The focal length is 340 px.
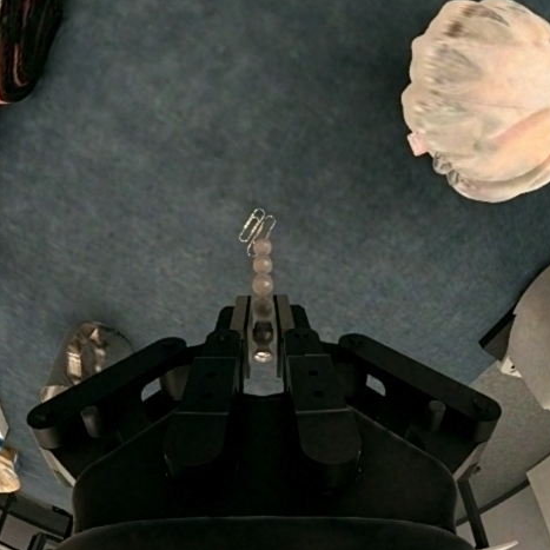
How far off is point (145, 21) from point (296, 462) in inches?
9.23

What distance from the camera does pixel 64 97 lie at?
0.181 meters

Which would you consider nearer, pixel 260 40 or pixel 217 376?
pixel 217 376

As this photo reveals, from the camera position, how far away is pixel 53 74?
0.171m

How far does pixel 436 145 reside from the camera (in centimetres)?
15.7

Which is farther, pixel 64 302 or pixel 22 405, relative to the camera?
pixel 22 405

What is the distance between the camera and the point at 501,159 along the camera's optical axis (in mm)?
139

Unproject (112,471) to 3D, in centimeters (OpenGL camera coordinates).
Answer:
(-3.4, -4.2, -5.8)

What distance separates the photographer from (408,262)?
0.258 m

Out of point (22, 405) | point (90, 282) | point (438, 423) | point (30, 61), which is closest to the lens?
point (438, 423)

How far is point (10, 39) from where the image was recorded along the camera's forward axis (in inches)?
4.68

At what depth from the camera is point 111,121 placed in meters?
0.194

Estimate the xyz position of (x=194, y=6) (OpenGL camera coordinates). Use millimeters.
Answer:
(-46, 163, -159)

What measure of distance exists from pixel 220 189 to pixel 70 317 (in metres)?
0.191

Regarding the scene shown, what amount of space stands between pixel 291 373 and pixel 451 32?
0.555 feet

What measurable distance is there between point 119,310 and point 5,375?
0.770 ft

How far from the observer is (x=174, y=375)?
0.349 ft
